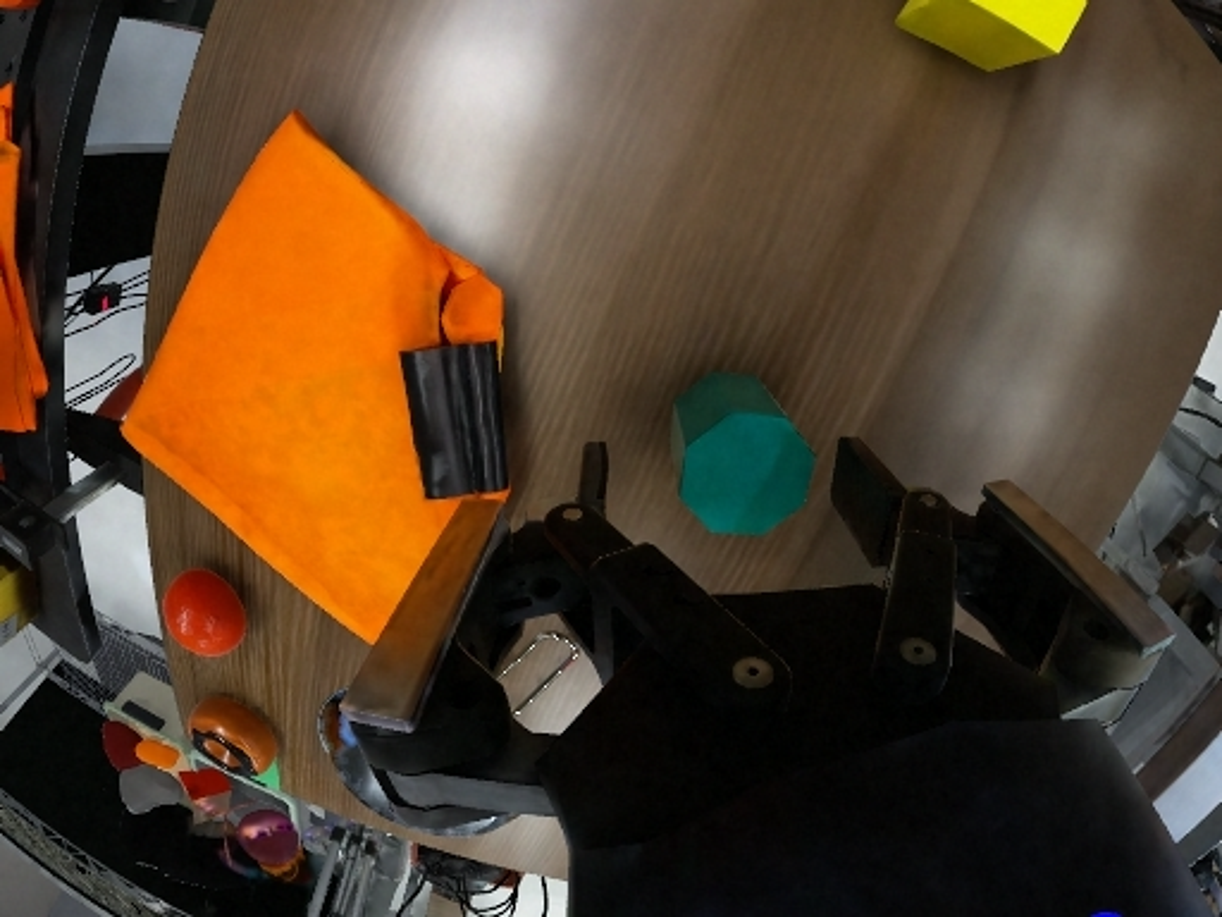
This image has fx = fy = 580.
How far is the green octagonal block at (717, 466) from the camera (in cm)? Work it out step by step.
Physical size ≈ 3.7 cm
Endpoints: (678, 495), (787, 417)
Apparent size = √((787 − 678)² + (495 − 417)²) = 134 px
Depth = focal length × physical size ÷ apparent size = 580 × 3.7 ÷ 134 = 16.0 cm
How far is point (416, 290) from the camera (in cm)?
15.8
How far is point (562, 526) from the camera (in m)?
0.115
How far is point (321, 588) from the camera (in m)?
0.207
